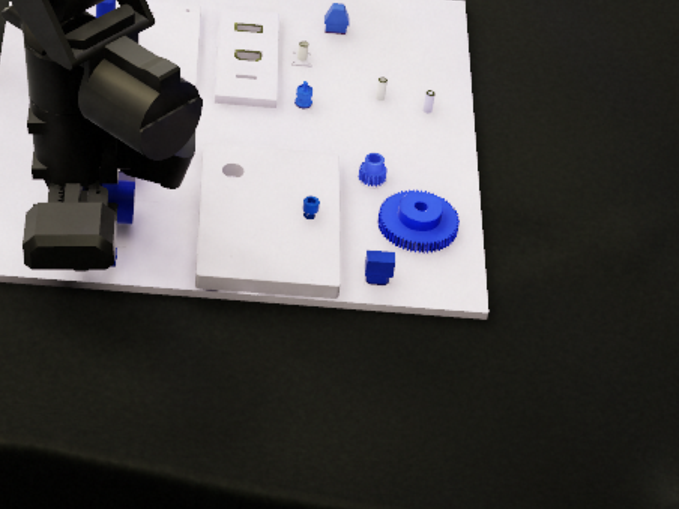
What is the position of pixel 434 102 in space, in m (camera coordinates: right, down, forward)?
(0.078, -0.124, 1.882)

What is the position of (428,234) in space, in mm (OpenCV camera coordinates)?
(68, -15, 1748)

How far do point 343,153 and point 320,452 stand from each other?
0.311 meters

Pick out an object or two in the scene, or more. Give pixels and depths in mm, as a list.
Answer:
- small blue block (379, 268): 1701 mm
- small blue gear (376, 161): 1799 mm
- large blue gear (440, 219): 1761 mm

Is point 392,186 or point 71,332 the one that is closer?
point 71,332

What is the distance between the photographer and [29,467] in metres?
1.581

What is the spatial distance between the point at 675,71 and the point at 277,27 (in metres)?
0.340

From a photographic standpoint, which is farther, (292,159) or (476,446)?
(292,159)

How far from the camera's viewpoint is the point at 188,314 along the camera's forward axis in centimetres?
168.2

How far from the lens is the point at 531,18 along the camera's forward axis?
199.4 cm

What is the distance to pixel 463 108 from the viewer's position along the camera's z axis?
1.881 metres

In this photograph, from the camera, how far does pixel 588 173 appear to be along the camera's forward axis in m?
1.850

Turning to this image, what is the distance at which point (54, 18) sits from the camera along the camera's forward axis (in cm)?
149.8

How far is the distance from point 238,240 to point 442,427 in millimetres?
216

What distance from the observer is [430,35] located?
6.391 feet

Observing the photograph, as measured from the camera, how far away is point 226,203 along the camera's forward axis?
174.3cm

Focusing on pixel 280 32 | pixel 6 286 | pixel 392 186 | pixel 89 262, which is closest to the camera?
pixel 89 262

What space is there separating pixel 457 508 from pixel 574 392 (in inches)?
5.87
